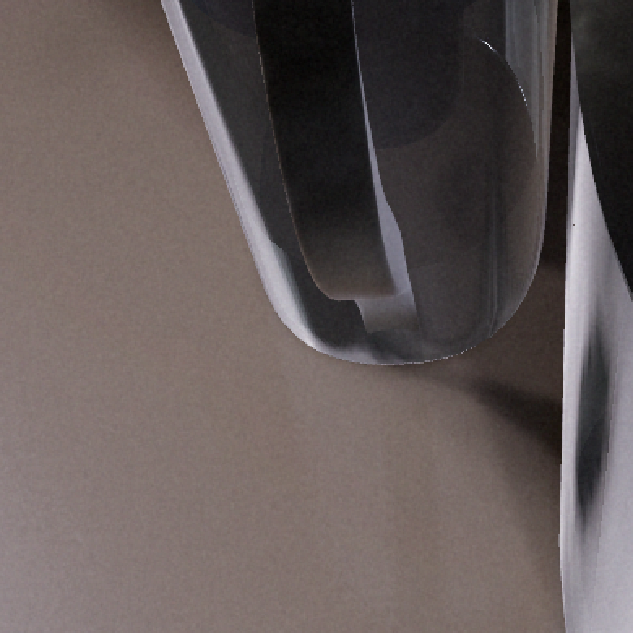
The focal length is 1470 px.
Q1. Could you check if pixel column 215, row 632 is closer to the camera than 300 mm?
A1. No

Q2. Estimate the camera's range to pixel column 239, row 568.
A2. 447 mm

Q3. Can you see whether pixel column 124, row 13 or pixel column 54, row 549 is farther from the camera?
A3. Pixel column 124, row 13

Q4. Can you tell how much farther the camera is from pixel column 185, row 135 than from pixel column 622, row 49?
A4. 319 mm

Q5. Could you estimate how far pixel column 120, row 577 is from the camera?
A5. 450 mm

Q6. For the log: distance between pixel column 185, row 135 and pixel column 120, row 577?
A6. 167 mm

